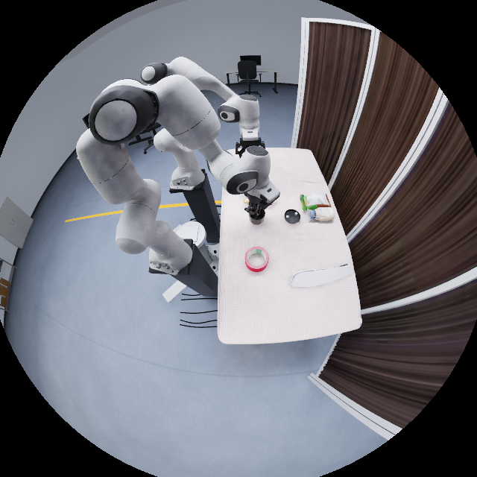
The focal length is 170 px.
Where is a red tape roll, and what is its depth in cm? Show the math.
Pixel: (252, 250)
Endpoints: (256, 246), (256, 272)
Size in the image = 272 - 246 = 26 px
Real size ≈ 10.5 cm
Distance from the camera = focal length * real size / size in the image = 170 * 10.5 / 26 = 68.7 cm
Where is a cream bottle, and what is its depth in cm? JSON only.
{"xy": [323, 211], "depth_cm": 77.6}
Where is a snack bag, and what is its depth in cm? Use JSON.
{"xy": [311, 204], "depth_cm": 80.6}
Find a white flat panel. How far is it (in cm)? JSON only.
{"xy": [322, 277], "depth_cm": 66.2}
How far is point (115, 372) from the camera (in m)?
1.030
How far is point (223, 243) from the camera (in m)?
0.796
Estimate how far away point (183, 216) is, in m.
1.790
